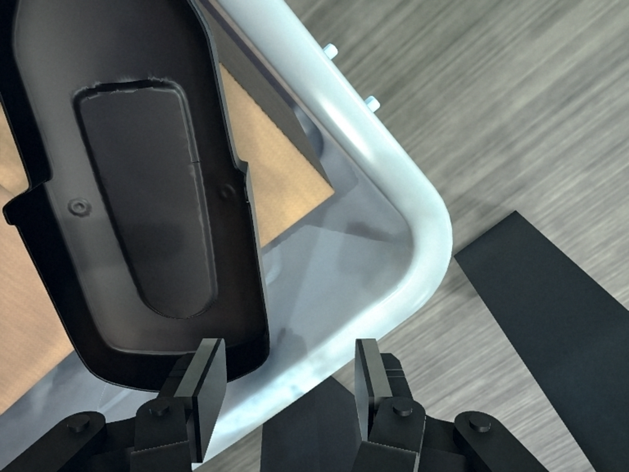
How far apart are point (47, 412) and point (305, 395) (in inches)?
18.43

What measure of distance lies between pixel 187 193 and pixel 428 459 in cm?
25.9

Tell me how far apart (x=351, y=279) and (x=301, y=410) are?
621 millimetres

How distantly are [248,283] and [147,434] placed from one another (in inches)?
9.76

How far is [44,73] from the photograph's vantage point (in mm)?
293

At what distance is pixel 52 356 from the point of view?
0.424 metres

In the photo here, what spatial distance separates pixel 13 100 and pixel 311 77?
17.9 centimetres

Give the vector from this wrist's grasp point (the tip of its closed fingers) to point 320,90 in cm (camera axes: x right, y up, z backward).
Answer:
(1.2, 12.6, -9.6)

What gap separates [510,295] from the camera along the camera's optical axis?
2.410 feet

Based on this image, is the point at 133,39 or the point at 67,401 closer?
the point at 133,39

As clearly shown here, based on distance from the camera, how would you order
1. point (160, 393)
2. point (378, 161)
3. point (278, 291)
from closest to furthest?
point (160, 393) < point (378, 161) < point (278, 291)

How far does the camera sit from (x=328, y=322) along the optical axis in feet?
1.124

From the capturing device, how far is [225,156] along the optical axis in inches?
12.60

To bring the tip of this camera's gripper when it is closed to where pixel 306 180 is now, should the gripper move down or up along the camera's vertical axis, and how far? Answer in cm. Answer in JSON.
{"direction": "up", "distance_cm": 8.6}

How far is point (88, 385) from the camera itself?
60.3 centimetres

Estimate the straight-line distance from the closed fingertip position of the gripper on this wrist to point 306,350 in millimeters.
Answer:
178

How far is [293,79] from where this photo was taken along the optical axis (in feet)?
0.847

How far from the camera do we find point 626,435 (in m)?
0.489

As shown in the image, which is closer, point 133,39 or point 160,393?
point 160,393

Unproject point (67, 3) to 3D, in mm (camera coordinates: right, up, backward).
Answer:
(-145, 136, -279)

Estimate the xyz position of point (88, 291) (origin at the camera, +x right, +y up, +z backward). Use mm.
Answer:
(-169, -41, -355)

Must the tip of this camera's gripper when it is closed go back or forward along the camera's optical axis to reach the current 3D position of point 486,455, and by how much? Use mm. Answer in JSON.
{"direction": "back", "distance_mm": 57}

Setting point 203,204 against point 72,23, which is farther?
point 203,204

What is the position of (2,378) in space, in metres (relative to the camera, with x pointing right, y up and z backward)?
(-0.285, -0.130, -0.434)

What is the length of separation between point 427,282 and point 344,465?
0.631 metres

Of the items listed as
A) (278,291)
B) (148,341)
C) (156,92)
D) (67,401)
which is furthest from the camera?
(67,401)

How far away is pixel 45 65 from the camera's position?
292mm
